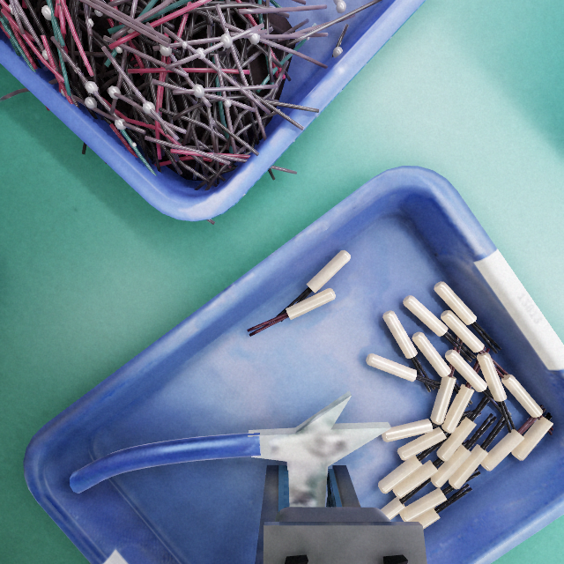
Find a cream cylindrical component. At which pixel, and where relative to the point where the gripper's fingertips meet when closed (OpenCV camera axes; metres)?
(396, 509), offset (0.044, 0.019, 0.017)

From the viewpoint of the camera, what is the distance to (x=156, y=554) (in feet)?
0.546

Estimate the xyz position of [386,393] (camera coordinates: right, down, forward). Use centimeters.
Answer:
(5.0, 5.3, 16.5)

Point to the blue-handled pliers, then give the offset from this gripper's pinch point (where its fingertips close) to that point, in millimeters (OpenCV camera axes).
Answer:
[315, 455], offset (3, -18, -5)

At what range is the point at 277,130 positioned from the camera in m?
0.136

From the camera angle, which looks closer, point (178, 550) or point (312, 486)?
point (312, 486)

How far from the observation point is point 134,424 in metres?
0.166

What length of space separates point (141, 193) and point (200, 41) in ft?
0.188

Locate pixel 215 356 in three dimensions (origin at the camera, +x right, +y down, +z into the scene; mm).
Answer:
(-31, 35, 163)

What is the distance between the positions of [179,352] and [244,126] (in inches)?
3.84

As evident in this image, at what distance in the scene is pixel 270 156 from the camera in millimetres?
135

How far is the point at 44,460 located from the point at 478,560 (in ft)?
0.636

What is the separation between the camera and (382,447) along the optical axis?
0.168 metres

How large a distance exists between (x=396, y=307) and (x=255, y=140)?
97 millimetres

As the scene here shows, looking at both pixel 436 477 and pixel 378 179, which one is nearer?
pixel 378 179

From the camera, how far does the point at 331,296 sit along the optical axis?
0.155 metres

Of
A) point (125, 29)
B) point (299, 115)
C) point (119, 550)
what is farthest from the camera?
point (119, 550)

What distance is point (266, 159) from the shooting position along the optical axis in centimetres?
13.5

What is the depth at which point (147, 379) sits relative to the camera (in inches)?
6.02
